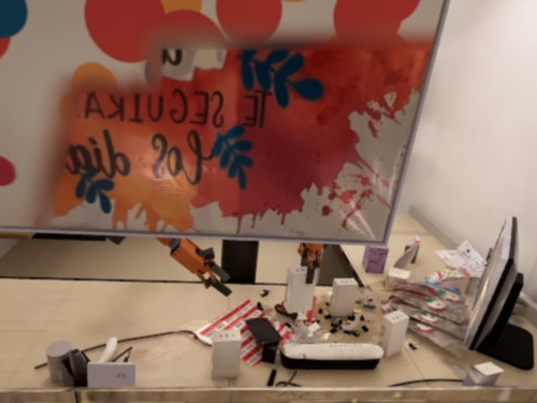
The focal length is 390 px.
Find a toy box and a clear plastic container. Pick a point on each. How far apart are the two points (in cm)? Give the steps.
Toy box: at (296, 301), depth ~ 117.3 cm
Clear plastic container: at (367, 308), depth ~ 148.1 cm
Difference across the image ~ 31.6 cm
Depth difference = 148.1 - 117.3 = 30.8 cm
Distance = sqrt(difference across the image**2 + depth difference**2) = sqrt(31.6**2 + 30.8**2) = 44.1 cm
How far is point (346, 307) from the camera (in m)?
1.44
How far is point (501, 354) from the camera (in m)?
1.31
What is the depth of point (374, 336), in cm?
136.3
